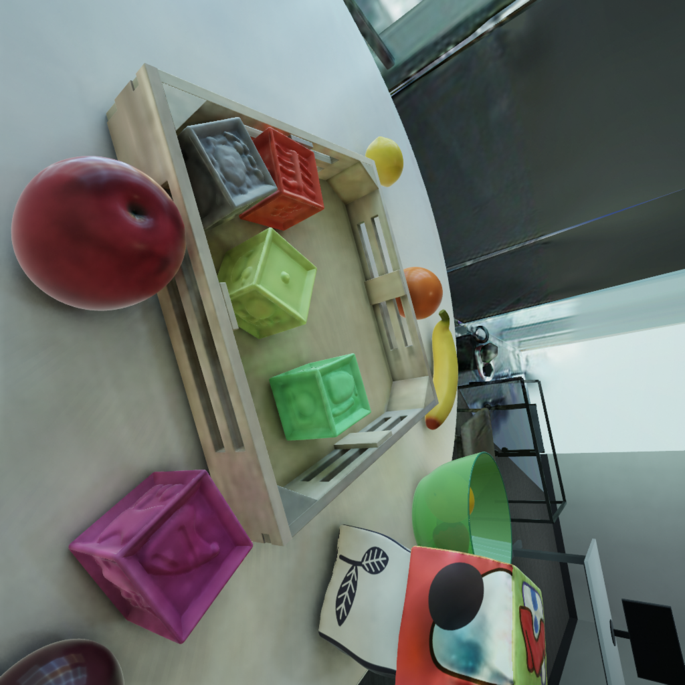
Looking through the camera, the yellow banana at 445,392 is about 55.1 centimeters away.
The distance between the lens and the magenta block at 166,517 is 18.5 centimeters.
Measured point to point, the yellow banana at 445,392 and the red apple at 81,255 are 47.7 centimeters apart.
The camera sees the patterned cube at 352,586 at a depth of 30.9 centimeters.
Looking at the red apple at 81,255 and the green block at 323,386, the camera sits closer to the red apple.
